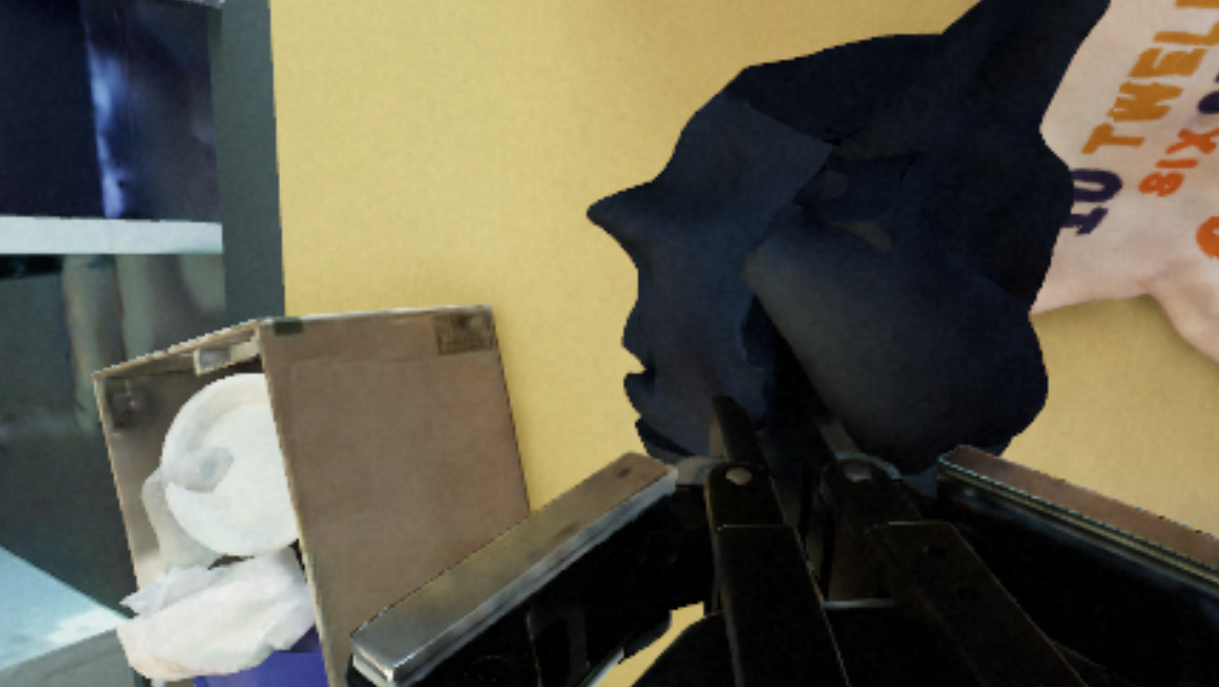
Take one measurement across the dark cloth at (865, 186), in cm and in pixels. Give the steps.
Physical span ≈ 13.7 cm
Edge pixels: (666, 163), (1070, 211)
Apparent span = √((1070 − 666)² + (211 − 163)²) = 407 px
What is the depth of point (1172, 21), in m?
0.416
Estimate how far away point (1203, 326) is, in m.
0.435
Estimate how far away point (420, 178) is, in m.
0.836
